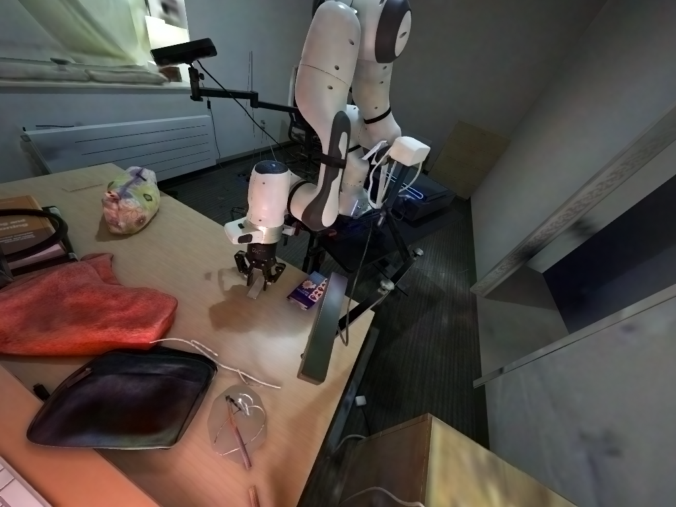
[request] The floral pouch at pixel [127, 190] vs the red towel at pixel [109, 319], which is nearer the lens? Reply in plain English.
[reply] In this photo, of the floral pouch at pixel [127, 190] and the red towel at pixel [109, 319], the one closer to the camera is the red towel.
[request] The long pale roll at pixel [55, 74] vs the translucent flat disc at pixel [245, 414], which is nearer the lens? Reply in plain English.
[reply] In this photo, of the long pale roll at pixel [55, 74] and the translucent flat disc at pixel [245, 414], the one closer to the camera is the translucent flat disc.
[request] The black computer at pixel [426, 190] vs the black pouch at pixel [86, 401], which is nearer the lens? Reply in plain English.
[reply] In this photo, of the black computer at pixel [426, 190] and the black pouch at pixel [86, 401], the one closer to the camera is the black pouch.
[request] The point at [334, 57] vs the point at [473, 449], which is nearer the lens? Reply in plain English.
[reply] In this photo, of the point at [334, 57] and the point at [473, 449], the one closer to the camera is the point at [334, 57].
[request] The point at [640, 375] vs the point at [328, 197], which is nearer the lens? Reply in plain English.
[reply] In this photo, of the point at [640, 375] and the point at [328, 197], the one closer to the camera is the point at [328, 197].
